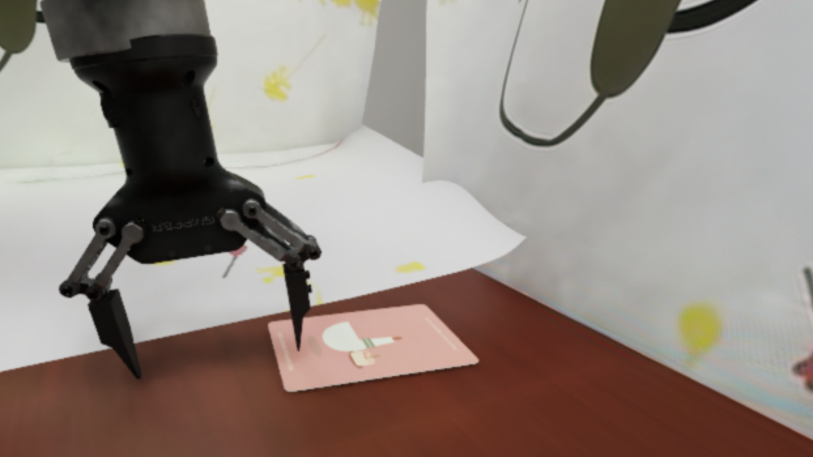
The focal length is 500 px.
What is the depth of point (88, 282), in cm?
28.6
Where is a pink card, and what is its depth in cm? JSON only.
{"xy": [340, 361], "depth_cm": 33.7}
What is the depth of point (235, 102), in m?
0.63
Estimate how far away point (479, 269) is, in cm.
51.2
